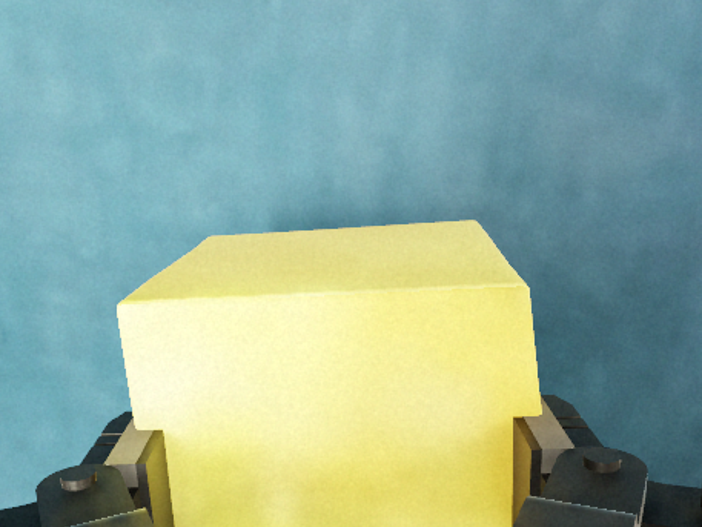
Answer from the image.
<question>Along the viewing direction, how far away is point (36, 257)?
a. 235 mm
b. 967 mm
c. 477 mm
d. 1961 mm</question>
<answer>a</answer>
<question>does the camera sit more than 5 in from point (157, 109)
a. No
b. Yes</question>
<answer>b</answer>
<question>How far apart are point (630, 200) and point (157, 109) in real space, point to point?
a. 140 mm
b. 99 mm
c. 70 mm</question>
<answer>a</answer>
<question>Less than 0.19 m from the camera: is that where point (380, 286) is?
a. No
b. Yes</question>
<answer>b</answer>
